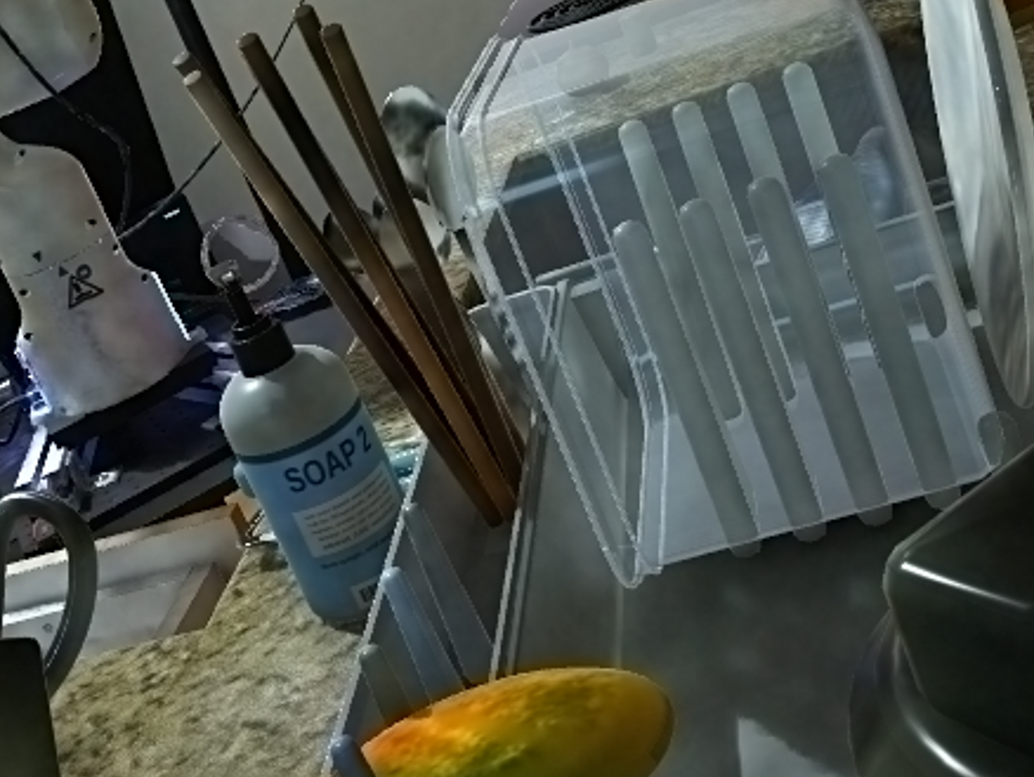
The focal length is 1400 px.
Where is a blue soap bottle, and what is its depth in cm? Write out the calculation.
Position in the image: (334, 464)
Opposite edges: (264, 512), (386, 455)
Size in pixels = sqrt((386 - 264)^2 + (512 - 455)^2) = 135 px
True size: about 6.5 cm
Depth = focal length * true size / size in pixels = 1400 * 6.5 / 135 = 67.4 cm
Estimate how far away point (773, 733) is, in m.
0.46
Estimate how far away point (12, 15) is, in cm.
121.6
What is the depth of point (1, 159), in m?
1.27
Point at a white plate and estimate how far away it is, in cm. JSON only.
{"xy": [966, 60], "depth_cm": 60.0}
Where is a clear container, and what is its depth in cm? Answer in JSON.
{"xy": [673, 190], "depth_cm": 49.0}
